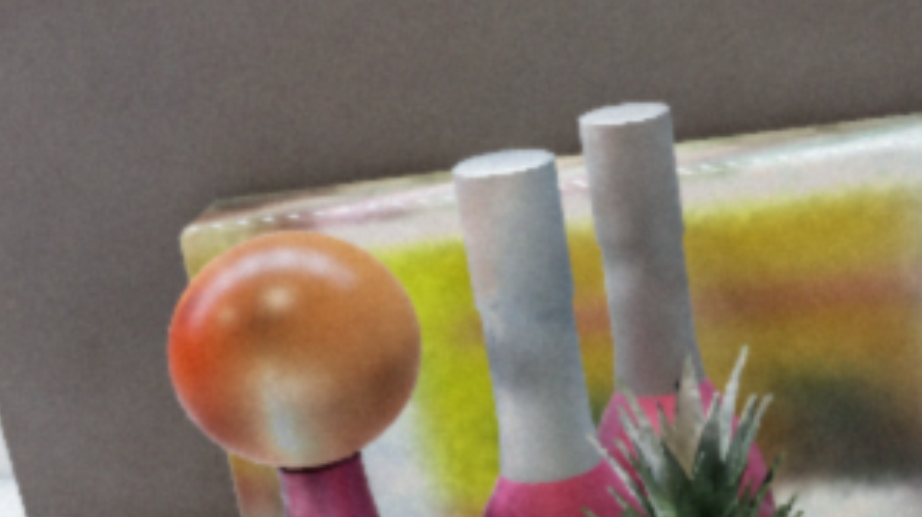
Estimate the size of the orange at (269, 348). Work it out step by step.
Physical size ≈ 8.3 cm
Edges: (168, 348), (423, 348)
Apparent size = 423 − 168 = 255 px
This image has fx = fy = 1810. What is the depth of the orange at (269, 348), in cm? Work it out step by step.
Depth = focal length × physical size ÷ apparent size = 1810 × 8.3 ÷ 255 = 58.9 cm
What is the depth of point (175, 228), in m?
0.860
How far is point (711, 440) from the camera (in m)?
0.517
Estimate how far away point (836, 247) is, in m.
0.790
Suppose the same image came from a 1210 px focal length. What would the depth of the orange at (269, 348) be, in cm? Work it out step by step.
Depth = focal length × physical size ÷ apparent size = 1210 × 8.3 ÷ 255 = 39.4 cm
